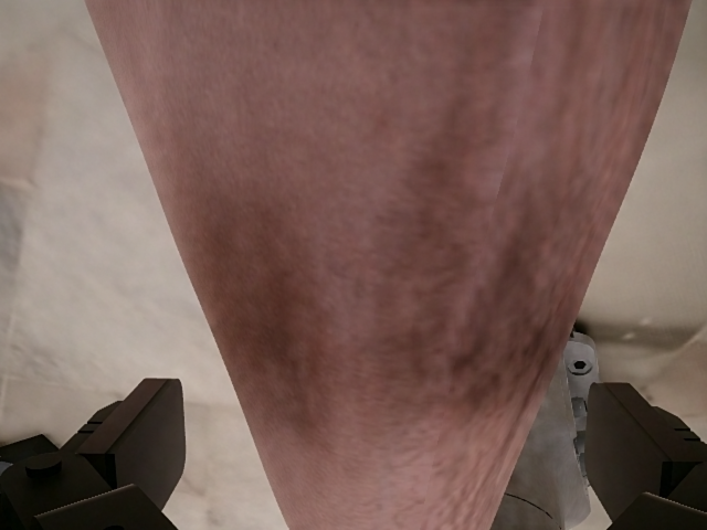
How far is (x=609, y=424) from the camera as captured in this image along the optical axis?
0.425 ft

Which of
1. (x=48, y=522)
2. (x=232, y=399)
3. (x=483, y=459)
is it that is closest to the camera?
(x=48, y=522)

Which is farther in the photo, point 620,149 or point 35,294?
point 35,294

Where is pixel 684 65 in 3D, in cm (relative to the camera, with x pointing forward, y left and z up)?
(37.9, -18.3, 11.0)

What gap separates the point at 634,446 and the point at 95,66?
0.404 metres

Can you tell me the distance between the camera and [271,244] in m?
0.111

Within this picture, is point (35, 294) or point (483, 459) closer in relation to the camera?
point (483, 459)

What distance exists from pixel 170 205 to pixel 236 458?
55.6 cm

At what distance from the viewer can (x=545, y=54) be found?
90mm

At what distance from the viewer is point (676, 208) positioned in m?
0.431

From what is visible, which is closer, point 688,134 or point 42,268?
point 688,134

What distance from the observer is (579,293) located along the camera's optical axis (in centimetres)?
11.6

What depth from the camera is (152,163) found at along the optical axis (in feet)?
0.441

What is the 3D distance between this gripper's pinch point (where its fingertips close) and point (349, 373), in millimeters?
43

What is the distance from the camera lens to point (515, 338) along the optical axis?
0.110 meters

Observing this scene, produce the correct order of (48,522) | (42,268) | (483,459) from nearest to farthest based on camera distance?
(48,522)
(483,459)
(42,268)

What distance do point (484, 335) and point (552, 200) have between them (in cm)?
2.4

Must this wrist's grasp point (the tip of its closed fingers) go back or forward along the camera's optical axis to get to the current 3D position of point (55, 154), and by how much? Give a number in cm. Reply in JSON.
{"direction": "forward", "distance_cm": 31.7}

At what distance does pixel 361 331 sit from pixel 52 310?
0.516 metres

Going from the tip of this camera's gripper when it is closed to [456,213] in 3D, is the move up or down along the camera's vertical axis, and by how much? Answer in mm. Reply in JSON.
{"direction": "up", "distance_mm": 40}

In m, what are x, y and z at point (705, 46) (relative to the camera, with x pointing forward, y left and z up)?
(0.371, -0.191, 0.118)

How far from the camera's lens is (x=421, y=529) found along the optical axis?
12.4 centimetres

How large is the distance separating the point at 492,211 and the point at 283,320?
3.9 centimetres

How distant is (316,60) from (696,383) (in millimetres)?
508

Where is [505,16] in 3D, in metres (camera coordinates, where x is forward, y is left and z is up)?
(0.088, -0.019, 0.032)

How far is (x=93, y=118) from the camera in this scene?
448mm

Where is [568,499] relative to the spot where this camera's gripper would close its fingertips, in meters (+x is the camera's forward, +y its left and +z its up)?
(0.286, -0.131, -0.118)
